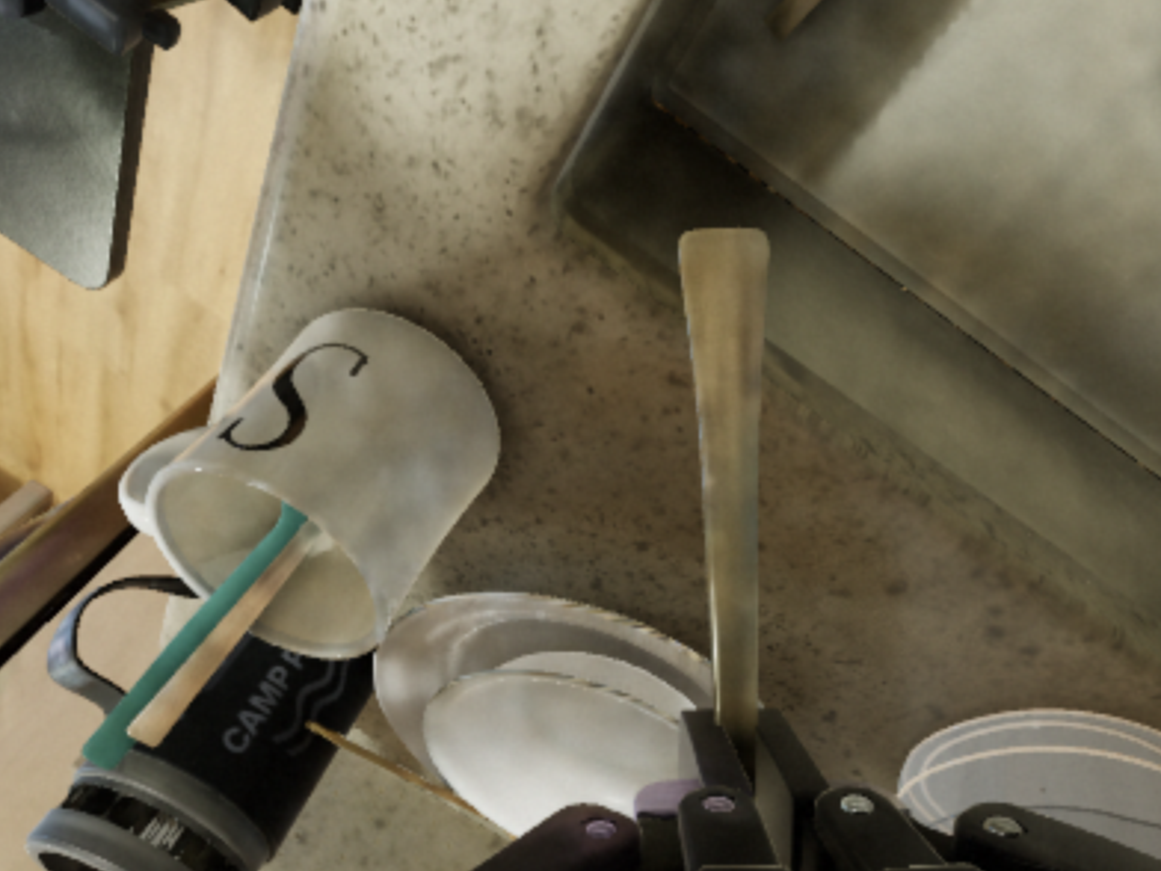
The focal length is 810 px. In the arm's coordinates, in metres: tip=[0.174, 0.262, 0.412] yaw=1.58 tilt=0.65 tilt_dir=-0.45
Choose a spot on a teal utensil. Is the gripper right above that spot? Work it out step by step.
Teal utensil: pixel (105, 742)
Where the gripper would land: (851, 187)
Gap right in the image ≈ -0.214 m
Gap up in the image ≈ -0.105 m
Image right, in the arm's axes = (cos(yaw), sin(yaw)) = (cos(1.58), sin(1.58)) = (-0.009, 1.000)
Image up, in the arm's axes = (-sin(yaw), cos(yaw)) = (-1.000, -0.009)
Move = gap right * image right + gap up * image up = -0.214 * (-0.009, 1.000) + (-0.105) * (-1.000, -0.009) = (0.107, -0.213) m
Goal = tip + move = (0.174, 0.262) + (0.107, -0.213) = (0.281, 0.049) m
Distance to move = sqrt(0.107^2 + (-0.213)^2) = 0.238 m
Lined up (within 0.02 m)? 0.238 >= 0.02, so no
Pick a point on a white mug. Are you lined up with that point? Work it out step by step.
White mug: pixel (383, 460)
Where the gripper would land: (851, 187)
Gap right in the image ≈ -0.130 m
Gap up in the image ≈ -0.022 m
Image right, in the arm's axes = (cos(yaw), sin(yaw)) = (cos(1.58), sin(1.58)) = (-0.009, 1.000)
Image up, in the arm's axes = (-sin(yaw), cos(yaw)) = (-1.000, -0.009)
Move = gap right * image right + gap up * image up = -0.130 * (-0.009, 1.000) + (-0.022) * (-1.000, -0.009) = (0.023, -0.130) m
Goal = tip + move = (0.174, 0.262) + (0.023, -0.130) = (0.197, 0.132) m
Distance to move = sqrt(0.023^2 + (-0.130)^2) = 0.132 m
Lined up (within 0.02 m)? 0.132 >= 0.02, so no
